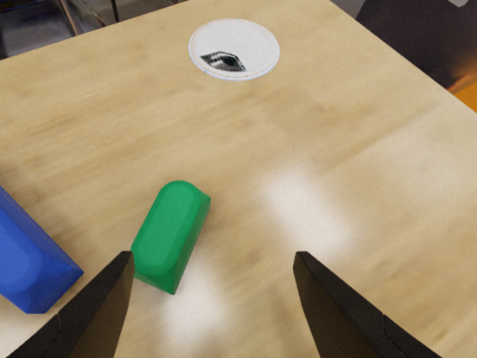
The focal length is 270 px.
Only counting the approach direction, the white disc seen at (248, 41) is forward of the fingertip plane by 227 mm.
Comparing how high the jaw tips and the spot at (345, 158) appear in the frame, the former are lower.
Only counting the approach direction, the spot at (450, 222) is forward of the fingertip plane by 75 mm.
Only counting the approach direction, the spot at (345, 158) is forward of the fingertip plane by 117 mm.
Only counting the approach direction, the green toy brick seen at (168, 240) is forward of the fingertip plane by 32 mm.
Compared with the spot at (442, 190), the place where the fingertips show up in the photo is lower.
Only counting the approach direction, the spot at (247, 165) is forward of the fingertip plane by 112 mm.
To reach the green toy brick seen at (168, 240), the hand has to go left.
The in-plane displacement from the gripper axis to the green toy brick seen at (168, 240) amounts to 23 mm left and 17 mm down.
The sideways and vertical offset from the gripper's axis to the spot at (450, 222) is 174 mm right and 36 mm down.
